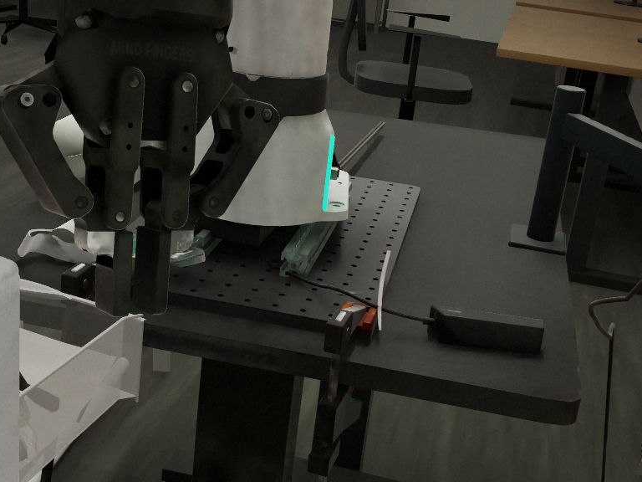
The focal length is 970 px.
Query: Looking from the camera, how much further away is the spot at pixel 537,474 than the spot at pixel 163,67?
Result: 170.9 centimeters behind.
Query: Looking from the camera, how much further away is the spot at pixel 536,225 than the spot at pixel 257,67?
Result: 23.4 centimeters behind.
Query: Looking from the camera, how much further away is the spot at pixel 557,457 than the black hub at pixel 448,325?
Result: 135.7 centimeters behind.
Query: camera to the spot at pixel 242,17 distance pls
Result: Close to 87.5 centimeters.
